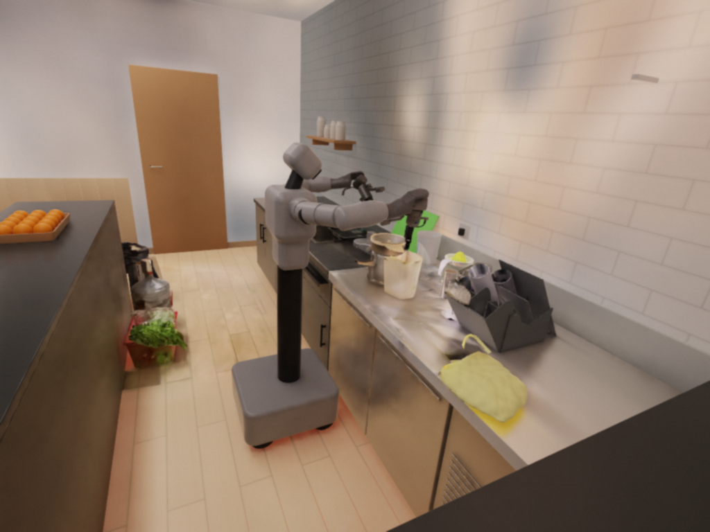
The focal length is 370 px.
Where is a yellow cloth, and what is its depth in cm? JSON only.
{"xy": [506, 395], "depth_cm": 114.8}
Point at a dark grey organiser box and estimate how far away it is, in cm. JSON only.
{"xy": [512, 322], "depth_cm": 142.7}
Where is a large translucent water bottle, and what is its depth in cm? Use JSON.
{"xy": [146, 296], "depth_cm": 274.0}
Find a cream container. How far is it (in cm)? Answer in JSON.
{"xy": [404, 267], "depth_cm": 178.7}
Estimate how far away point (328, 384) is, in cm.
207.9
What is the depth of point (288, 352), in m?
2.000
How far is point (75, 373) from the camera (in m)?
1.412
